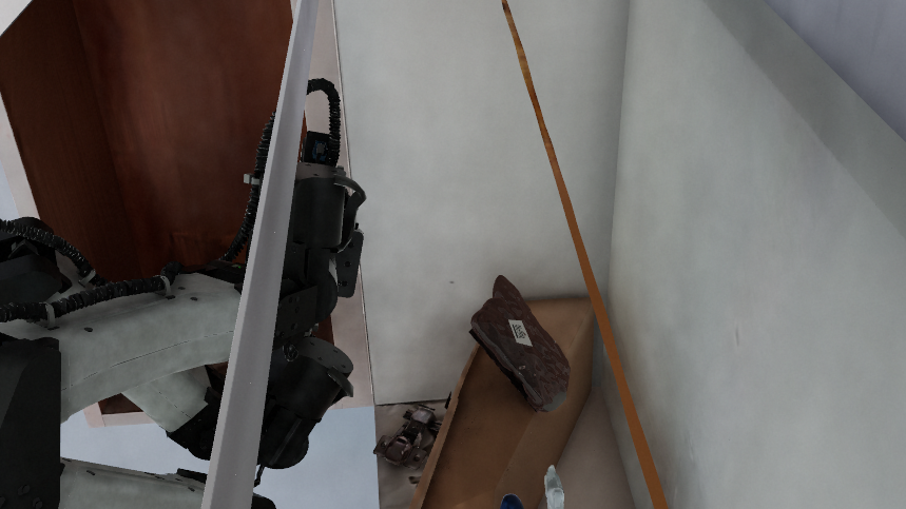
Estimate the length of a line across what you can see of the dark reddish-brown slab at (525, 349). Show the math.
Physical size ≈ 12.5 cm
Edges: (486, 302), (566, 398)
Size in the image = √((566 - 486)² + (398 - 302)²) = 125 px
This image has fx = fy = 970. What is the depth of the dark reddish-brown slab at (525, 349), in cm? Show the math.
Distance from the camera = focal length · physical size / size in the image = 970 · 12.5 / 125 = 97.0 cm
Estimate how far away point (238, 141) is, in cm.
128.1
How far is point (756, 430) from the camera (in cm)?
64.3
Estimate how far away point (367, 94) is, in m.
0.947
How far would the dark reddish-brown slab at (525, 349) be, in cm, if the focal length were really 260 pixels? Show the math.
Distance from the camera = focal length · physical size / size in the image = 260 · 12.5 / 125 = 26.0 cm
